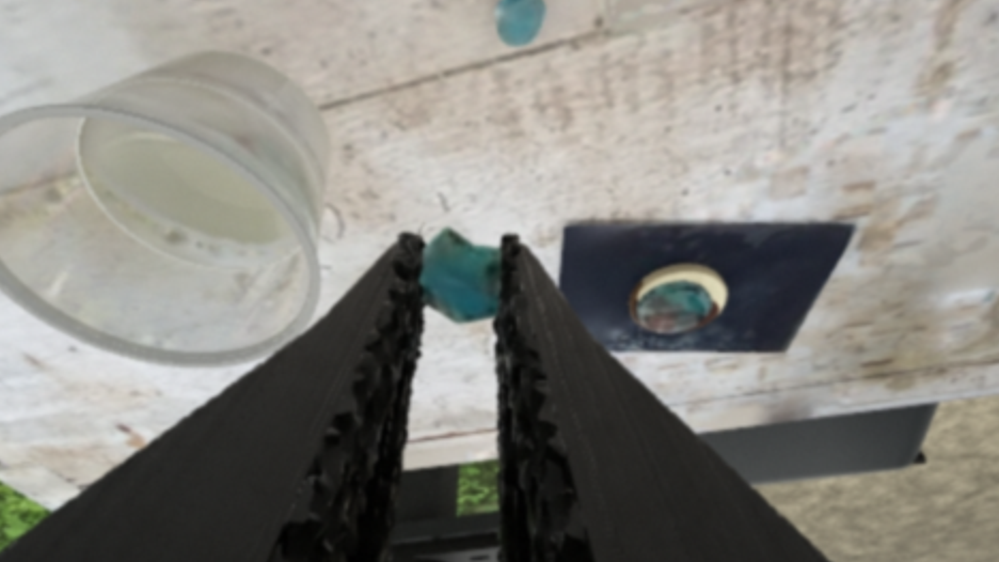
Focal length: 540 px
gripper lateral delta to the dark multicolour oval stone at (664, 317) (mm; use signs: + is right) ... +80
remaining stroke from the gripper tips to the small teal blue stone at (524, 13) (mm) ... 90
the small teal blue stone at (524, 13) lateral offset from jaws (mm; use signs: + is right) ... +14
